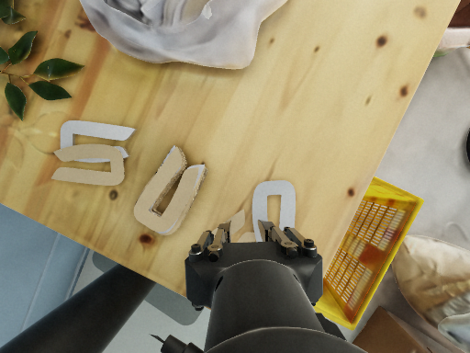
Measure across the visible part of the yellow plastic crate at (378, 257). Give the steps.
Physical size: about 59.2 cm
Opposite edges: (333, 320), (399, 188)
Size in the image = sqrt((399 - 333)^2 + (320 - 188)^2) = 148 px
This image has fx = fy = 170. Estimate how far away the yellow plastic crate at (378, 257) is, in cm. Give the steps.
Distance from the camera = focal length * physical size / size in the image = 170 * 59.2 / 148 = 68.0 cm
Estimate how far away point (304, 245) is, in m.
0.113
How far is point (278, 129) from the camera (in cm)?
25.6
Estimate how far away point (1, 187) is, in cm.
28.5
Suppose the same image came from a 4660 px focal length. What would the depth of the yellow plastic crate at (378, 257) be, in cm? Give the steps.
Distance from the camera = focal length * physical size / size in the image = 4660 * 59.2 / 148 = 1864.0 cm
